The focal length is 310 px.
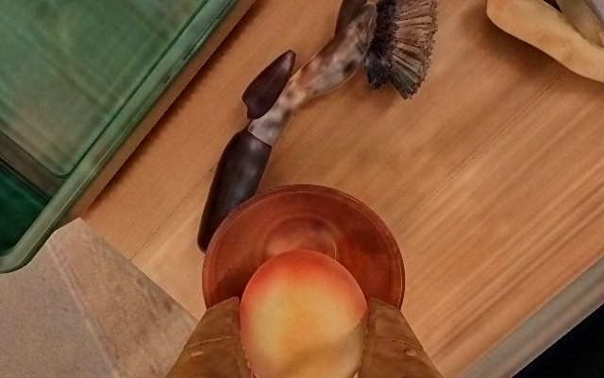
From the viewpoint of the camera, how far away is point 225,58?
254mm

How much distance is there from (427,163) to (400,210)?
1.83 inches

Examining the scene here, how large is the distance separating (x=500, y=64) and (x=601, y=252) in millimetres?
193

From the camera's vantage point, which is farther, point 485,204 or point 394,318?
point 485,204

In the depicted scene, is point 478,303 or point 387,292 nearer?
point 387,292

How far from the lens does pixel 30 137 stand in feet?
0.844

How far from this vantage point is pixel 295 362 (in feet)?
0.461

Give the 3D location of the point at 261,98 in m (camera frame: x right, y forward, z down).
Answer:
(-0.028, 0.221, -0.064)

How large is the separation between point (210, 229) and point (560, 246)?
305 mm

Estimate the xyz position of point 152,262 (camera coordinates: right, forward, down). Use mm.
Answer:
(-134, 282, 66)

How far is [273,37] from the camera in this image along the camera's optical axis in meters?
0.251

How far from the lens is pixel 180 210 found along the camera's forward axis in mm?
274

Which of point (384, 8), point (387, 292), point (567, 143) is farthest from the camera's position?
point (567, 143)

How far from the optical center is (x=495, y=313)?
0.954 feet

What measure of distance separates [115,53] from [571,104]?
1.223 feet

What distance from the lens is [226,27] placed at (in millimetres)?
231

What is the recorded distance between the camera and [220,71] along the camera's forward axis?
25.5cm
